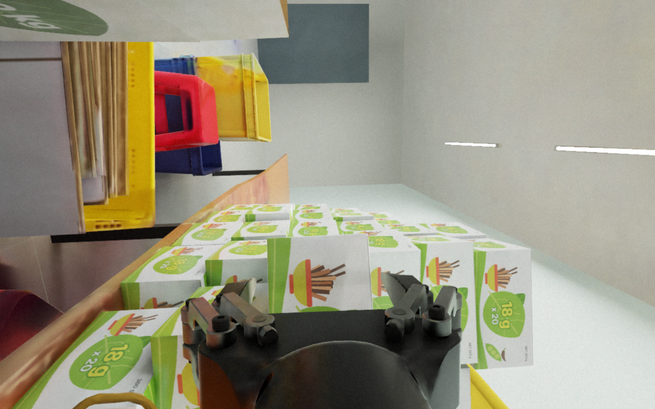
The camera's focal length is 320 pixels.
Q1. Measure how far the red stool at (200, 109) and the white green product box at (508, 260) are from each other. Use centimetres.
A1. Approx. 116.3 cm

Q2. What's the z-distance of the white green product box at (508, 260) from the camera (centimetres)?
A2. Approx. 37.1 cm

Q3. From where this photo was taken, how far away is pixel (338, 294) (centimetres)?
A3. Approx. 22.0 cm

